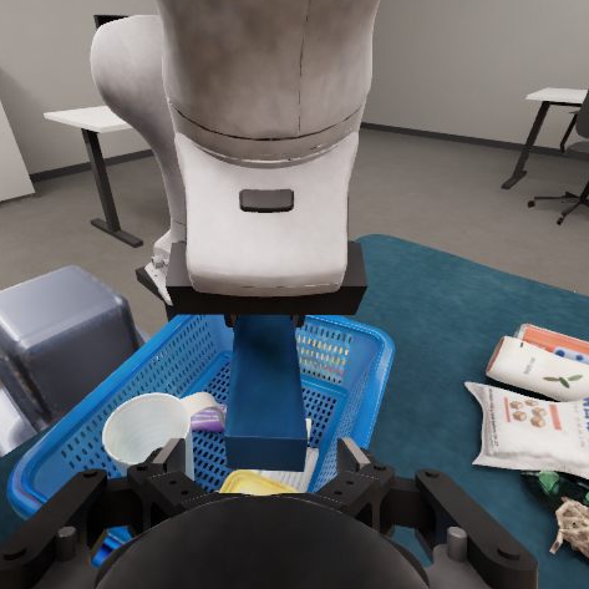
Estimate how far from the lens the white bottle at column 519, row 361 is. Measure in centimetres. Answer in JSON.

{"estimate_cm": 50.5}

From the white bottle at column 519, row 361, how far is point column 94, row 358 in centimetres? Answer in JSON.

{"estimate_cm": 65.5}

What is the distance between the camera and the blue box at column 269, row 376 in centimetres? Answer in JSON.

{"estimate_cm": 26.3}

Please tell me the depth of point column 169, row 96 as seen from the camera. Measure in centimetres. Answer in JSON.

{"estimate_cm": 15.1}

